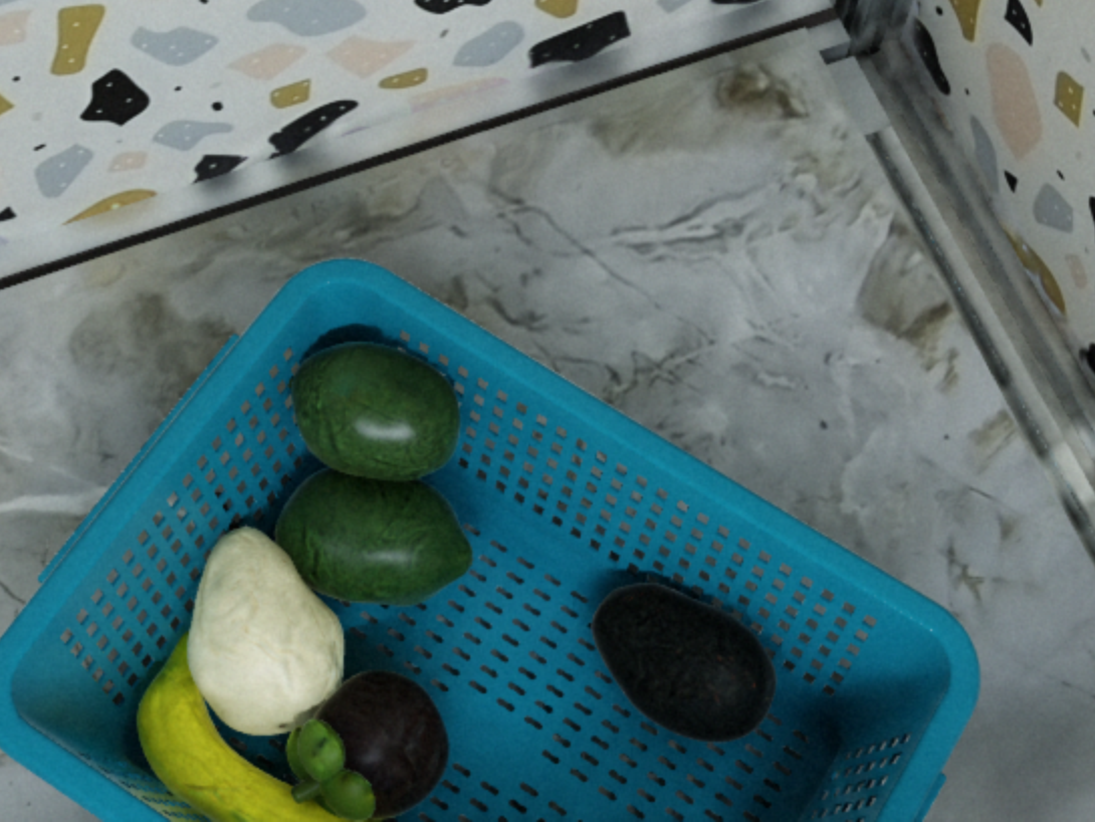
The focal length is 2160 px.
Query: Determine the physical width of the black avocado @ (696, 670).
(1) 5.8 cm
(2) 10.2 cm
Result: (1) 5.8 cm
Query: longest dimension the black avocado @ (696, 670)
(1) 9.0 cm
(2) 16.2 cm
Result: (1) 9.0 cm
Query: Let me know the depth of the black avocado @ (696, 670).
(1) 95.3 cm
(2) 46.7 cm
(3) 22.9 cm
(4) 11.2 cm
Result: (1) 95.3 cm
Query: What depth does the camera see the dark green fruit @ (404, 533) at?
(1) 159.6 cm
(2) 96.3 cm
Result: (2) 96.3 cm
